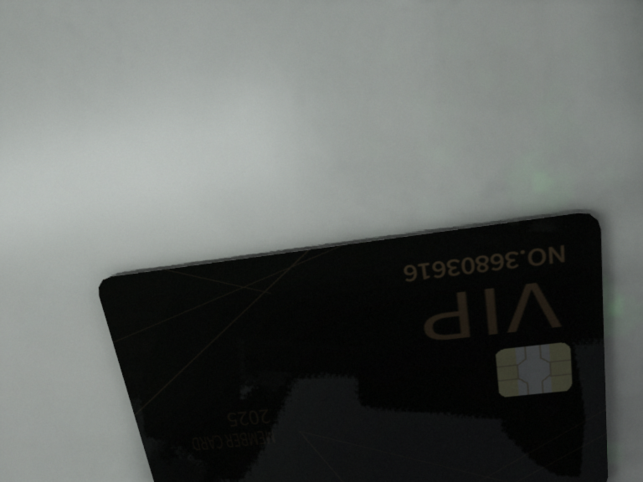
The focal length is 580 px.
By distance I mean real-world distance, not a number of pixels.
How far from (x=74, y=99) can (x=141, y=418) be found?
0.194 ft

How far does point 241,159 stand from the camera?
0.095 meters

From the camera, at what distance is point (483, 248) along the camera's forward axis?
9.5cm

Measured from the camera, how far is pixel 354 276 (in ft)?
0.322

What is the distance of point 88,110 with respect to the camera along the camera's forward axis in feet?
0.312

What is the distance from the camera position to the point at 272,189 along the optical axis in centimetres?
9.7

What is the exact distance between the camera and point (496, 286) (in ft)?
0.318

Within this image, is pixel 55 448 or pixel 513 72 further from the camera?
pixel 55 448

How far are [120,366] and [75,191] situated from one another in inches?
1.30

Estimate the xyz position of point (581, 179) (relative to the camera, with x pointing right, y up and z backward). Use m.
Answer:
(0.041, 0.010, -0.092)

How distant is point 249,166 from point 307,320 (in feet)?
0.093

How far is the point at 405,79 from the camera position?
0.090m

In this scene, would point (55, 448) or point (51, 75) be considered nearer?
point (51, 75)

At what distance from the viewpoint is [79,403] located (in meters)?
0.112

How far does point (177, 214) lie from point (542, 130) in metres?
0.061

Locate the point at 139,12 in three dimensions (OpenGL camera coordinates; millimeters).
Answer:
(-28, 35, -90)

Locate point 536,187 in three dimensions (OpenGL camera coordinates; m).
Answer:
(0.034, 0.009, -0.093)

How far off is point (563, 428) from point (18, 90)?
4.31 inches

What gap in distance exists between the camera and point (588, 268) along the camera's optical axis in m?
0.095
